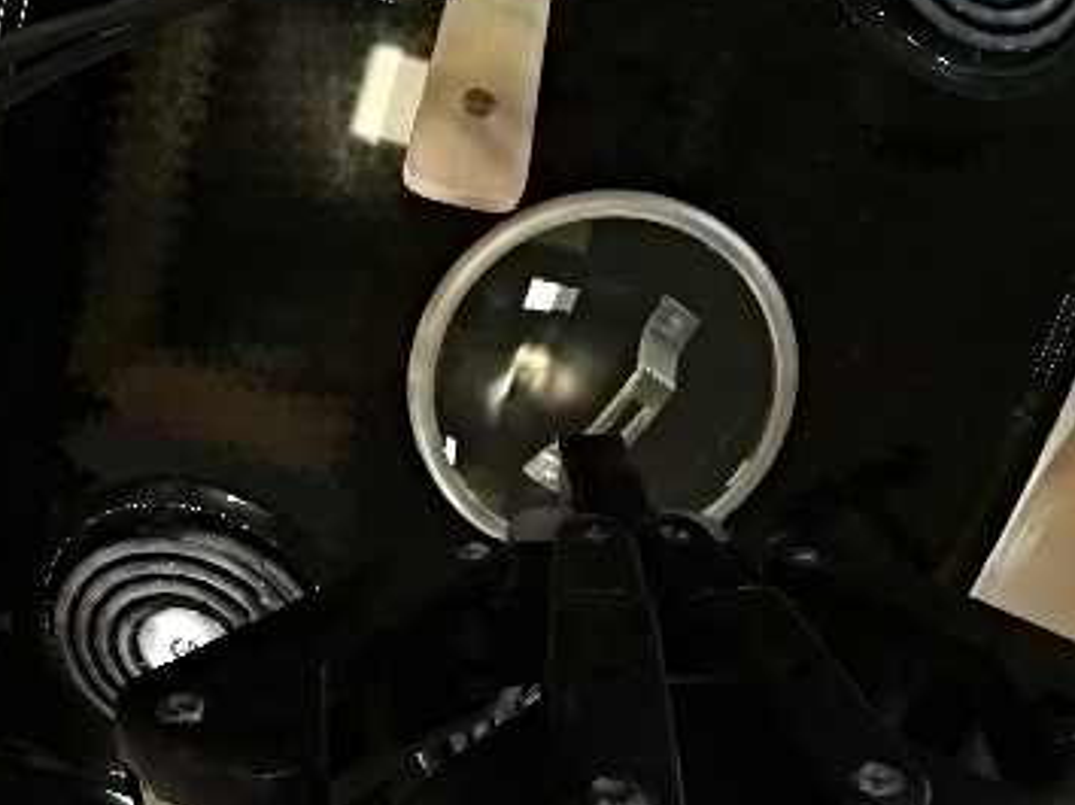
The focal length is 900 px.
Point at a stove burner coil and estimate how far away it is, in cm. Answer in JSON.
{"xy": [177, 618], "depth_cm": 43.1}
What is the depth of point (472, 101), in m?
0.191
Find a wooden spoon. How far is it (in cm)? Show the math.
Position in the image: (508, 10)
Endpoints: (431, 55), (540, 70)
Size in pixels = √((540 − 431)² + (70 − 55)²) = 110 px
Real size ≈ 2.5 cm
Depth = focal length × real size / size in pixels = 900 × 2.5 / 110 = 20.5 cm
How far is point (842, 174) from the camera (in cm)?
36.8
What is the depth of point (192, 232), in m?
0.379
